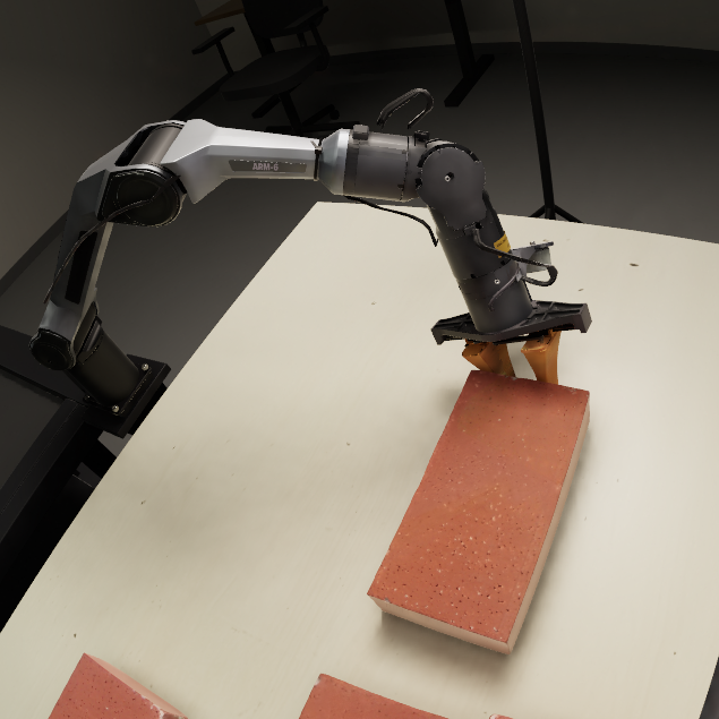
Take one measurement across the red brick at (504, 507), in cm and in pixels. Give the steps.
Actual size ≈ 12.4 cm
Endpoints: (422, 477), (557, 527)
Apparent size = √((557 - 422)² + (527 - 477)²) = 144 px
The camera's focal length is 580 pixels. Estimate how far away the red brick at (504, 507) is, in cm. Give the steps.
Depth = focal length × actual size / apparent size = 580 × 12.4 / 144 = 49.9 cm
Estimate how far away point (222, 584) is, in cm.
53.6
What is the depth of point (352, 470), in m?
0.581
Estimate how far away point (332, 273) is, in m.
0.800
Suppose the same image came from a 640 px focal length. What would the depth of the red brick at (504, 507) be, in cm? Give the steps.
Depth = focal length × actual size / apparent size = 640 × 12.4 / 144 = 55.1 cm
